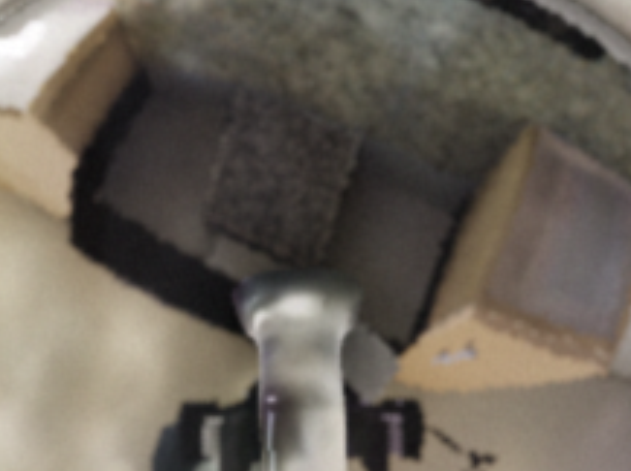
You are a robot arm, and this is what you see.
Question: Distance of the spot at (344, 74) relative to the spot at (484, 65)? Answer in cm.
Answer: 3.0 centimetres.

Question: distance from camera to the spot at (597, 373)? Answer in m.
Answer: 0.125 metres.

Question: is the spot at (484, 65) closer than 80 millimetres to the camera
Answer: No.

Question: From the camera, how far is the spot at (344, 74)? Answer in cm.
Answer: 13.4 centimetres.

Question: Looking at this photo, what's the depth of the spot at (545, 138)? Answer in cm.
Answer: 13.4 centimetres.

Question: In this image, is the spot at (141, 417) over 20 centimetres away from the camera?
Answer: No.

